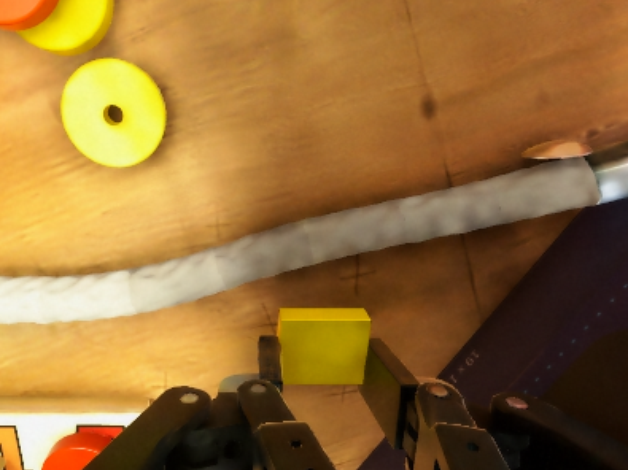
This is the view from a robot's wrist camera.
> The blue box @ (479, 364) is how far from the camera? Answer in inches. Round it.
about 8in
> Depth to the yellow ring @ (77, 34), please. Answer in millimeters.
about 138mm
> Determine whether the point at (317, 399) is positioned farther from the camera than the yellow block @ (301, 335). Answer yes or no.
yes
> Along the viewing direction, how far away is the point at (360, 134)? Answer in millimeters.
about 174mm
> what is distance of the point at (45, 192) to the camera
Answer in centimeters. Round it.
about 16cm
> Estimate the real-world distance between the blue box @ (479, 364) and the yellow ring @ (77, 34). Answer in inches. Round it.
about 8in
